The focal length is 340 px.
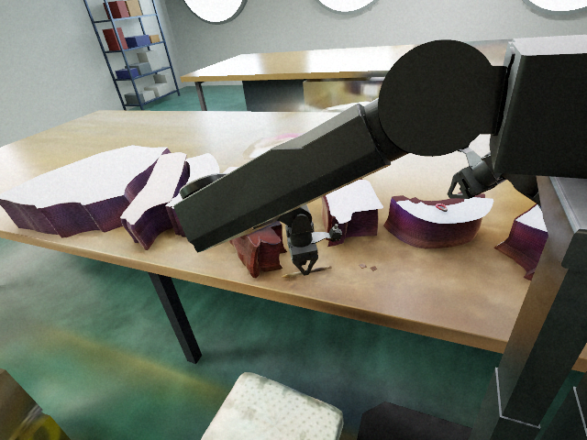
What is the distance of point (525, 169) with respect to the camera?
1.173ft

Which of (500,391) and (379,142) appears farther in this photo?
(500,391)

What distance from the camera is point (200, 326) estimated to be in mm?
1794

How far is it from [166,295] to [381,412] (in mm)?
887

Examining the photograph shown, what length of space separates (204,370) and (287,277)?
93.3cm

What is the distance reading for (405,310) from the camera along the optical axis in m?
0.797

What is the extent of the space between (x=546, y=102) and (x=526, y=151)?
5.0 cm

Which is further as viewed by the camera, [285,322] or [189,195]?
[285,322]

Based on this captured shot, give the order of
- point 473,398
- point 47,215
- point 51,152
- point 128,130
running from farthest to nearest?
point 128,130 > point 51,152 > point 473,398 > point 47,215

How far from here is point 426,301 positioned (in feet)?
2.668

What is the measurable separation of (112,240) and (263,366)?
863 millimetres

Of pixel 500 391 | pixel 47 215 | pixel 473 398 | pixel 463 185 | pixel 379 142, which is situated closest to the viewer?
pixel 379 142

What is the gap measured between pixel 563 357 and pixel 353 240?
68.6 centimetres

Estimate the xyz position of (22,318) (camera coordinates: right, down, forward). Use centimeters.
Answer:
(-156.8, 57.0, 198.0)

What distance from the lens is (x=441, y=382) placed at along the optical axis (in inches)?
55.78

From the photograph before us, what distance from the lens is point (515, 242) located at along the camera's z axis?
2.940 feet

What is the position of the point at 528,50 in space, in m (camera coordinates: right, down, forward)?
(0.221, -0.159, 0.322)

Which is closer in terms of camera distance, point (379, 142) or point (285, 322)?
point (379, 142)

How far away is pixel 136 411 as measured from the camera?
1.449m

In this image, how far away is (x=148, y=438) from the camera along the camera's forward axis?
135.0cm

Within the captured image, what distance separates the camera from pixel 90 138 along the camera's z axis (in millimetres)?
2202

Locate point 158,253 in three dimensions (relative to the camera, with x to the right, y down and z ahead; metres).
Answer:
(-0.428, 0.106, 1.084)

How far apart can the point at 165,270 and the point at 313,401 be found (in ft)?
1.833
